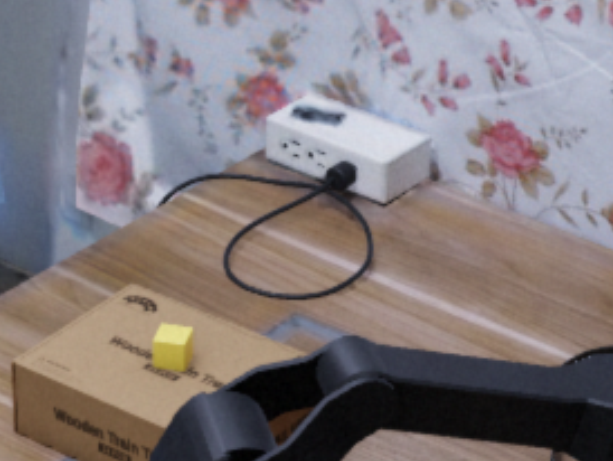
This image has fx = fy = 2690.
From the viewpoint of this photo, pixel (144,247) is 2.36 metres away.
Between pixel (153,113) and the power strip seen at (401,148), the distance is 0.33 metres.
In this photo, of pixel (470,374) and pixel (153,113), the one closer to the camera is pixel (470,374).
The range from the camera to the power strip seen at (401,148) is 2.42 metres.
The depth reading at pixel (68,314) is 2.26 metres.
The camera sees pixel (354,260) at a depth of 2.34 metres.
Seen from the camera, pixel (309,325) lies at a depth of 2.25 metres.
